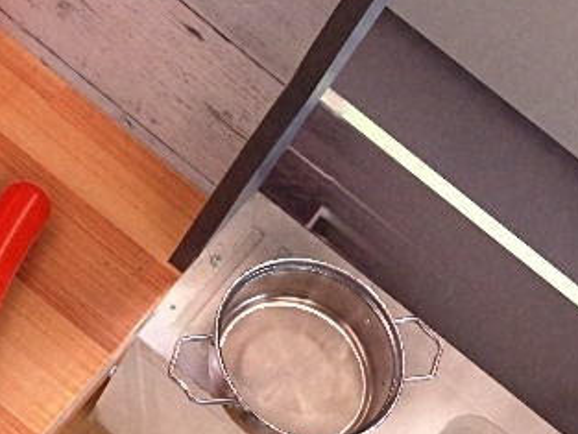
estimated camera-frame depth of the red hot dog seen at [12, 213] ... 4.5 ft
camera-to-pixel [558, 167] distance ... 7.2 ft
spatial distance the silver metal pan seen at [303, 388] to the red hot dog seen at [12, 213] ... 0.5 ft
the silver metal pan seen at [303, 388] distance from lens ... 4.5 ft
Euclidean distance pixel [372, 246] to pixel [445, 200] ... 0.2 ft
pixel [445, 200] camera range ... 4.4 ft
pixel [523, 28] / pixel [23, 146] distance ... 2.4 ft
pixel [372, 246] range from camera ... 4.6 ft
